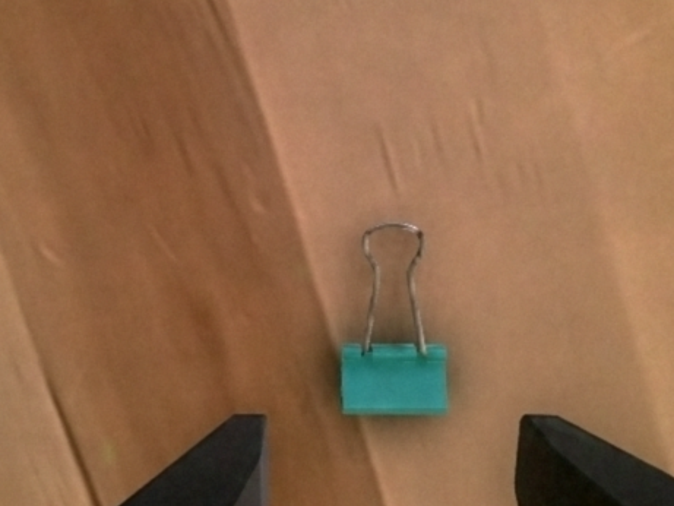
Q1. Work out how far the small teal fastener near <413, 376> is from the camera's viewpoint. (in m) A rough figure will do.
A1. The distance from the camera to the small teal fastener near <413, 376> is 0.13 m.

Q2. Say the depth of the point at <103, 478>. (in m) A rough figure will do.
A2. From the lens, the point at <103, 478> is about 0.14 m away.

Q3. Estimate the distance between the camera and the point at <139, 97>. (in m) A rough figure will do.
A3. The estimated depth of the point at <139, 97> from the camera is 0.13 m.

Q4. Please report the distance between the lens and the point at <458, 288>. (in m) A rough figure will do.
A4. In camera coordinates, the point at <458, 288> has a depth of 0.14 m.

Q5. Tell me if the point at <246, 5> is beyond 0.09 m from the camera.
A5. Yes

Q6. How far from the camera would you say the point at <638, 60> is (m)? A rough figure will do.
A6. The distance from the camera to the point at <638, 60> is 0.13 m.

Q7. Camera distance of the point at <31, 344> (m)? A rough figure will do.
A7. The image puts the point at <31, 344> at a depth of 0.14 m.

